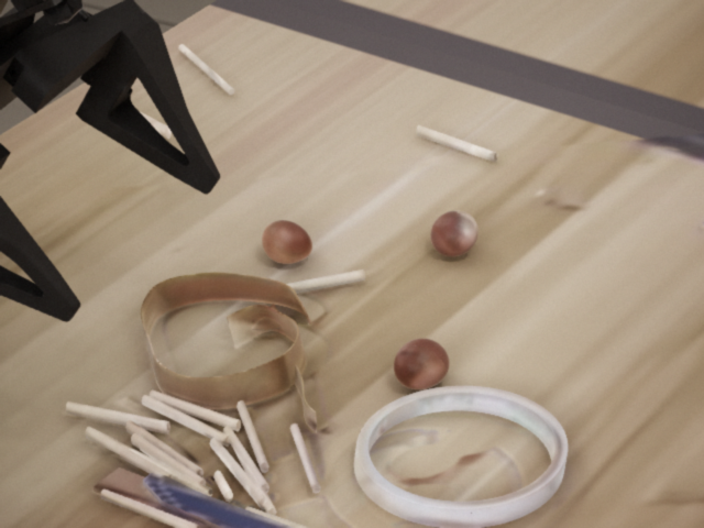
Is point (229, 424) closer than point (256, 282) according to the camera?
Yes

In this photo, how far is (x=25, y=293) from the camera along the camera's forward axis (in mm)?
1107

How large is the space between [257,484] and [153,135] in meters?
0.173

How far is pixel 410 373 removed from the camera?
117.5 centimetres

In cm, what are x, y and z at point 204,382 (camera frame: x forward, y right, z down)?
(116.4, -6.6, 5.3)

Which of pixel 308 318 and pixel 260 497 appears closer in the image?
pixel 260 497

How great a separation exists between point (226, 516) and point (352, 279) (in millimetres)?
198

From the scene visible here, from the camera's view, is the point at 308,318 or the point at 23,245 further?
the point at 308,318

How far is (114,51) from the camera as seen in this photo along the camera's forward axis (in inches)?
45.60

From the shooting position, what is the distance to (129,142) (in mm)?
1187

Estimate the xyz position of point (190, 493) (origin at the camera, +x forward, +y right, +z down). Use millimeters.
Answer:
(1112, -69, 98)

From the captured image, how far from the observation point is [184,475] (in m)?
1.125

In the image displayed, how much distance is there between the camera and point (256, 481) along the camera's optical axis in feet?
3.676

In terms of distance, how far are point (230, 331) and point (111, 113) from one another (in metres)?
0.116

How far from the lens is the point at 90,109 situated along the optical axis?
1.191 m

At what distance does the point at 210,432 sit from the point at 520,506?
14.6 cm

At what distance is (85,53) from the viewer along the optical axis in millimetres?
1134
